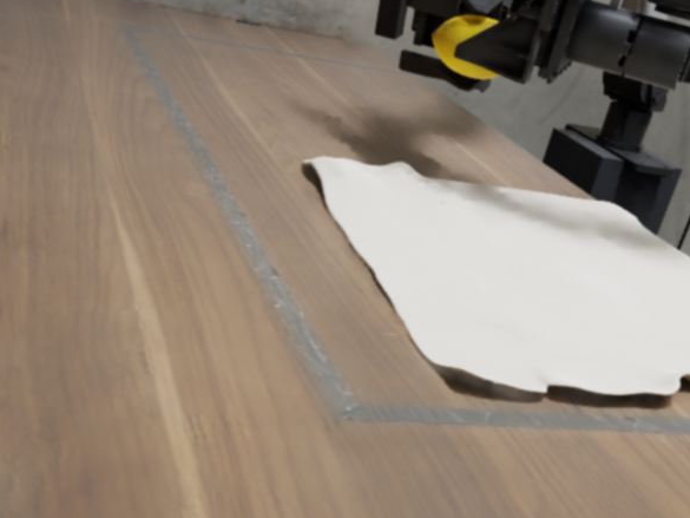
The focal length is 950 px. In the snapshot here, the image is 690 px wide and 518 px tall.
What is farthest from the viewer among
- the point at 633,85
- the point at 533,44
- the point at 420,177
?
the point at 633,85

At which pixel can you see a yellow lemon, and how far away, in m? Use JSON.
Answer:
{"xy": [444, 34], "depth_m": 0.940}

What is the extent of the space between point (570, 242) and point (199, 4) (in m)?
0.97

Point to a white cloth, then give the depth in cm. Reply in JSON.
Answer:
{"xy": [632, 312], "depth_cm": 76.8}

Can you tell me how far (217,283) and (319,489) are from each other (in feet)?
0.74

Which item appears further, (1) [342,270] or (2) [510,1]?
(2) [510,1]

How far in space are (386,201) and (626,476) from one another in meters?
0.41

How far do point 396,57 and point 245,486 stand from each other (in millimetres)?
1443

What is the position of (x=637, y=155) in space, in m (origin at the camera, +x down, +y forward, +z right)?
(-0.149, 1.388, 0.423)

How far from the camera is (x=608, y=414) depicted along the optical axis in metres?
0.60

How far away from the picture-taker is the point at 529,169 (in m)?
1.16

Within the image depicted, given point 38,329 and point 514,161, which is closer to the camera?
point 38,329

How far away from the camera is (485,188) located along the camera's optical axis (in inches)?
40.28

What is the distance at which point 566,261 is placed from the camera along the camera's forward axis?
852 millimetres

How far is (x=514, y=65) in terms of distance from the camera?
2.976 feet

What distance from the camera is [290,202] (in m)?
0.84

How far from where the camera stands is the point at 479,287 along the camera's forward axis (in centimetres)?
74.1

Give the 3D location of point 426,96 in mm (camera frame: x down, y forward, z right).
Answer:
(-244, 1447, 122)

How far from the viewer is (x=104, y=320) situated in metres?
0.56
